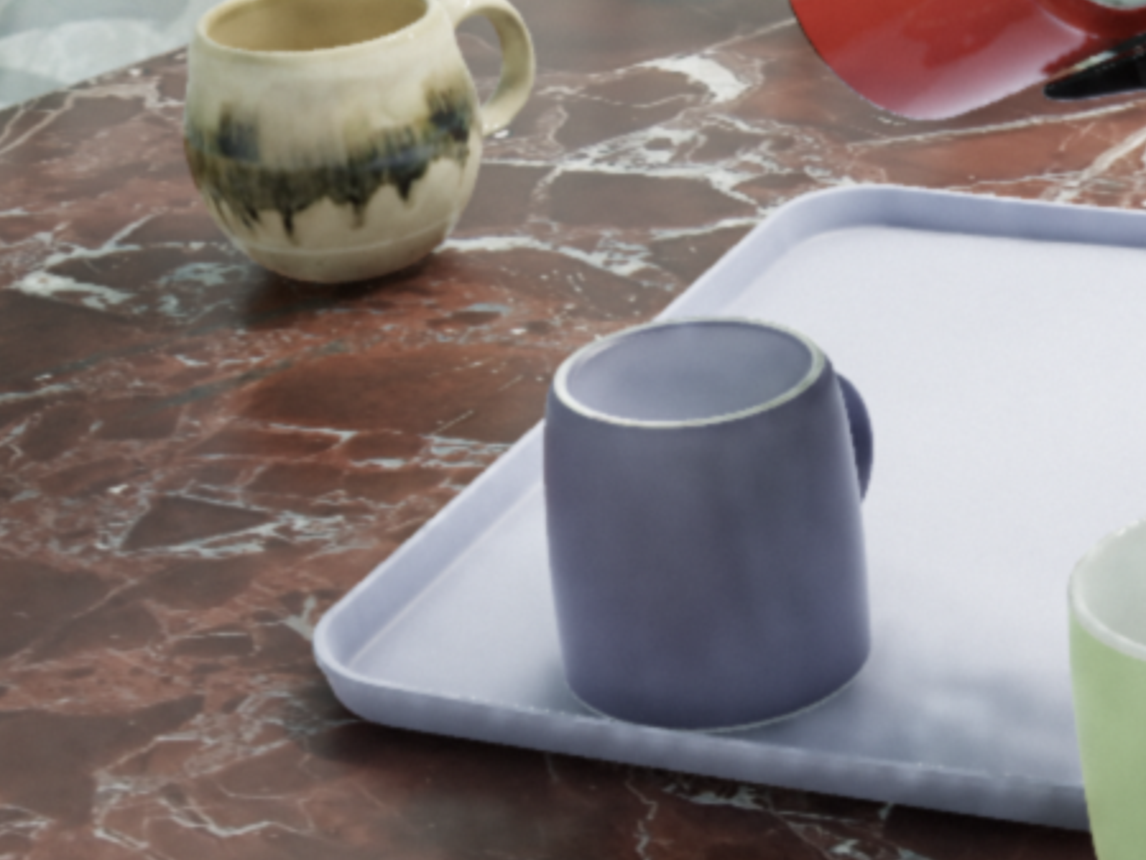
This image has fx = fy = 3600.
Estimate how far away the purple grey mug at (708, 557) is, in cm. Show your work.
Real size ≈ 11.6 cm
Opposite edges: (708, 317), (708, 731)
Size in pixels = 731 − 317 = 414 px
Depth = focal length × real size ÷ size in pixels = 3600 × 11.6 ÷ 414 = 100.9 cm
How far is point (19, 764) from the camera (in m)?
0.976
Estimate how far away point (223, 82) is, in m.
1.218
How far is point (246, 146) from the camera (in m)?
1.219
